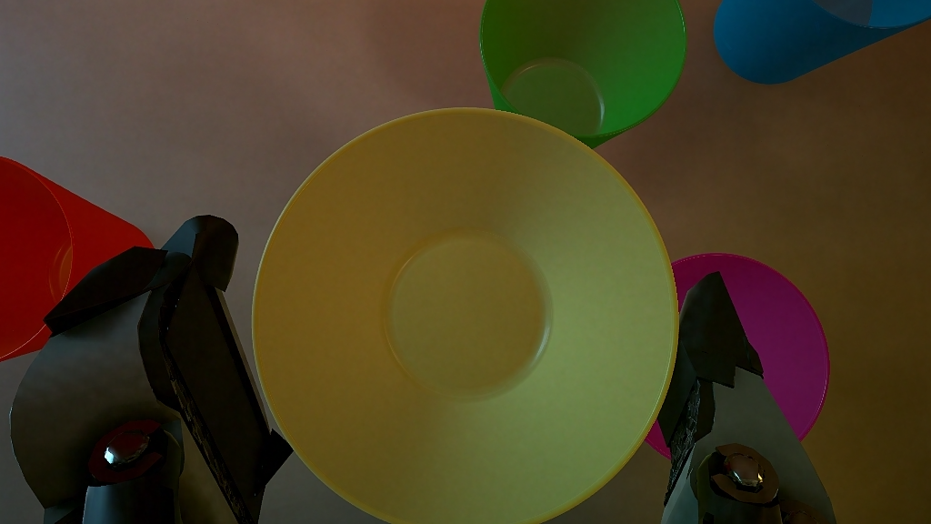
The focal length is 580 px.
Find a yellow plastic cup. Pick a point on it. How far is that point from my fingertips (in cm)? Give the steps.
Where the fingertips would meet: at (465, 283), depth ~ 13.0 cm
Yellow plastic cup: at (449, 387), depth ~ 18.7 cm
Forward = object depth - fingertip depth = 18.7 - 13.0 = 5.7 cm
Right of the fingertips ~ -0.5 cm
Down from the fingertips ~ 3.6 cm
Distance = sqrt(forward**2 + right**2 + down**2) = sqrt(5.7**2 + (-0.5)**2 + 3.6**2) = 6.8 cm
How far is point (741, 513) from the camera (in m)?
0.071
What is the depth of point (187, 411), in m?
0.085
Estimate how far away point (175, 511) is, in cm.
6.8
